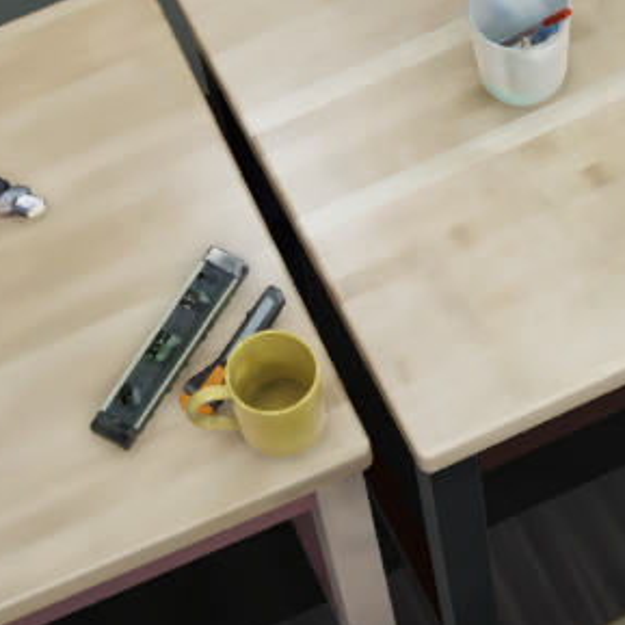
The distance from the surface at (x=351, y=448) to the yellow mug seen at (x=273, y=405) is 0.09 metres.
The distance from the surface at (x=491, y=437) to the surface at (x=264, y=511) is 0.22 metres.
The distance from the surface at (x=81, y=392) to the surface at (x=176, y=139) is 0.28 metres.
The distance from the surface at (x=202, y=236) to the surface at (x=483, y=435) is 0.35 metres.
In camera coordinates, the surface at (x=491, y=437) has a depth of 2.77 metres.
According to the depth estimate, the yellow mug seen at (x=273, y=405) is 2.78 metres from the camera.
